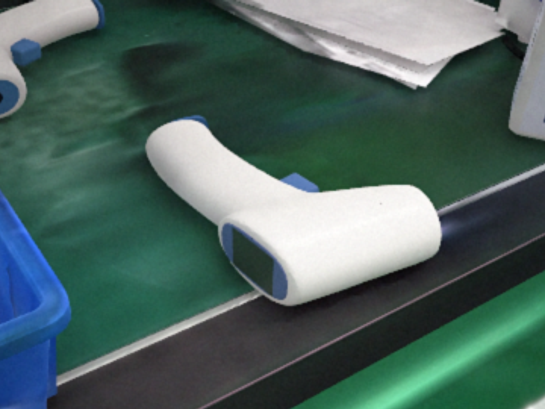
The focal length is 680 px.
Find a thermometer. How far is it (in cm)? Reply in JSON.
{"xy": [274, 218], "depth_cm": 28.3}
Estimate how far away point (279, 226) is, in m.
0.28
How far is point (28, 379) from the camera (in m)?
0.22
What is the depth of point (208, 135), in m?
0.35
